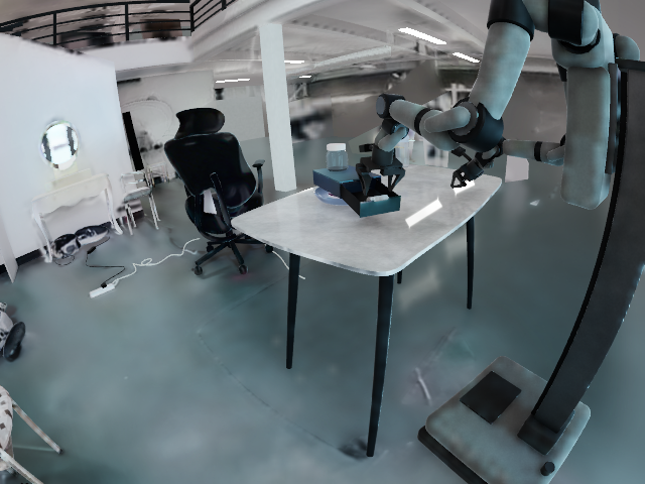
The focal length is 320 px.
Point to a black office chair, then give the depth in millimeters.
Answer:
[237, 197], 2049 millimeters

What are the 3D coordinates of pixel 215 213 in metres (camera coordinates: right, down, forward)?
(-0.740, -0.198, 2.102)

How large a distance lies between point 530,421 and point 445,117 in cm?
87.0

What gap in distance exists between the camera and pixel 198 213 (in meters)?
2.05

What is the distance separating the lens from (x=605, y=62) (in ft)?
1.17

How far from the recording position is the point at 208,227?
6.975 ft

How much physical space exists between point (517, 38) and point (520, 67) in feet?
0.16

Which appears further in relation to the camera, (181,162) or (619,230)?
(181,162)

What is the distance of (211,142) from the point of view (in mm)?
1908

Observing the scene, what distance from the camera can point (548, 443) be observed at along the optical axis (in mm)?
621

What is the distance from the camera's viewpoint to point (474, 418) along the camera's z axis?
0.83m

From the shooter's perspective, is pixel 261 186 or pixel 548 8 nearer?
pixel 548 8

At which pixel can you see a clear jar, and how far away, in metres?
[335,160], 1.100 metres

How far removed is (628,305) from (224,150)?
6.906 ft

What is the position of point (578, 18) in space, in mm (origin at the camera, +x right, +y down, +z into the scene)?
(402, -350, 292)

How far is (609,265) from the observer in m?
0.47

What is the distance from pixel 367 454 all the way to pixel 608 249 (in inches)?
38.02

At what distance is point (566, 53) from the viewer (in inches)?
15.60

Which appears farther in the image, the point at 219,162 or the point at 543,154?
the point at 219,162
